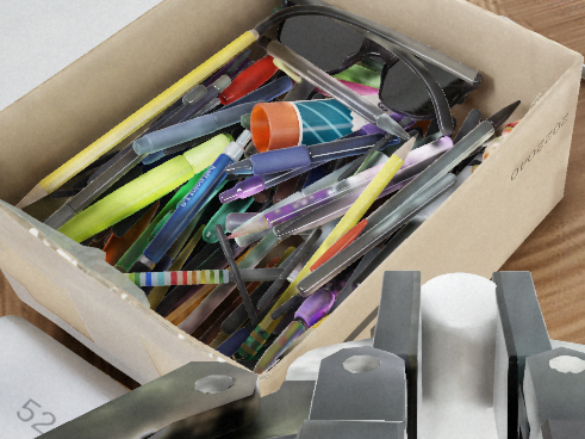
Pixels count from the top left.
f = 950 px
[INFO] fingertip plane to the lime highlighter at 168,174 (metres): 0.316
[INFO] axial distance tip to the sunglasses at 422,69 (metres): 0.351
[INFO] the sunglasses at 422,69 lateral offset from jaws (metres; positive means left): 0.009
[INFO] L/R offset from the fingertips to the lime highlighter at 168,174 (metres; count left as positive): 0.140
